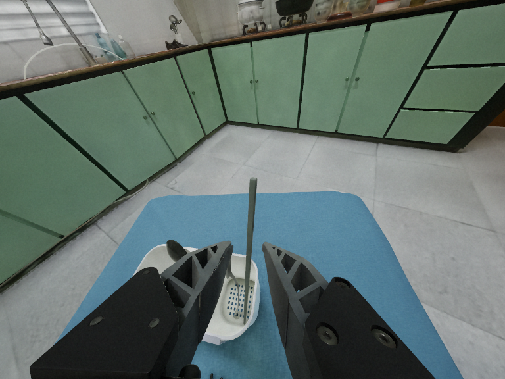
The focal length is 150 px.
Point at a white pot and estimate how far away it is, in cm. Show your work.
Position in the image: (248, 16)
Endpoints: (238, 15), (262, 10)
Apparent size = sqrt((262 - 238)**2 + (15 - 10)**2) = 25 px
Actual size ~ 22.5 cm
Distance = focal length * actual size / apparent size = 150 * 22.5 / 25 = 135.0 cm
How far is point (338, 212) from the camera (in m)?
0.35
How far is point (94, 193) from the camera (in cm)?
104.6
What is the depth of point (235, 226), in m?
0.36
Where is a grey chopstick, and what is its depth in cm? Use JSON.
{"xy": [251, 187], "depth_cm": 13.9}
